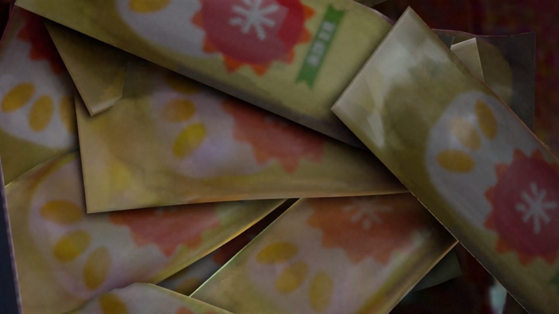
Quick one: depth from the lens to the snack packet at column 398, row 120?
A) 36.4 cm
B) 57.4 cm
B
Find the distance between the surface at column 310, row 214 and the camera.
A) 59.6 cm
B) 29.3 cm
A
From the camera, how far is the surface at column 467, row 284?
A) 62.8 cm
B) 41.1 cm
A
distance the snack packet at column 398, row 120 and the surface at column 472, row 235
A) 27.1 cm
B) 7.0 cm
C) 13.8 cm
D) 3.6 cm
D
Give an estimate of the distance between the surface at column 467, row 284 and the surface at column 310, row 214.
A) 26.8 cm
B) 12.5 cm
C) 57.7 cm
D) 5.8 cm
D
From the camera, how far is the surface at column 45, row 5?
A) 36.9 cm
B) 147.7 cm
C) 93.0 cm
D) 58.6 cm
D
